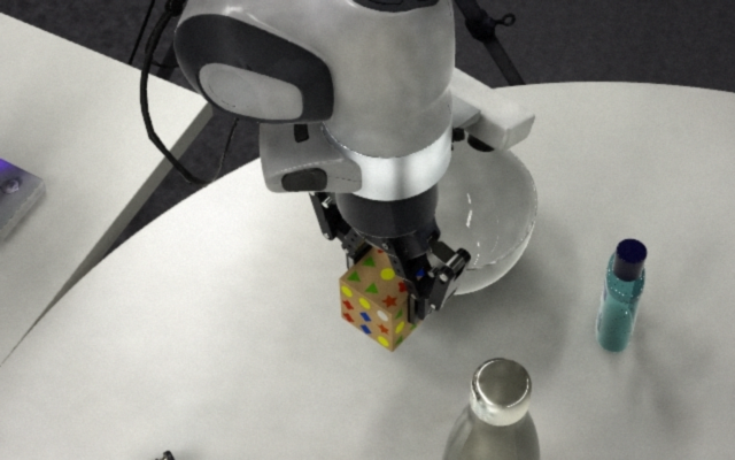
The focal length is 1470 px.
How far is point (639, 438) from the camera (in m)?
1.190
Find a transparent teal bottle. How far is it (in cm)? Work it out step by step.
Position in the image: (619, 294)
Edge pixels: (600, 299), (638, 307)
Size in pixels = sqrt((638 - 600)**2 + (307 - 299)**2) = 39 px
Real size ~ 3.2 cm
Distance = focal length * real size / size in pixels = 1470 * 3.2 / 39 = 120.6 cm
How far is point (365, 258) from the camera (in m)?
1.149
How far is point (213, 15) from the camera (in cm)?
91.1
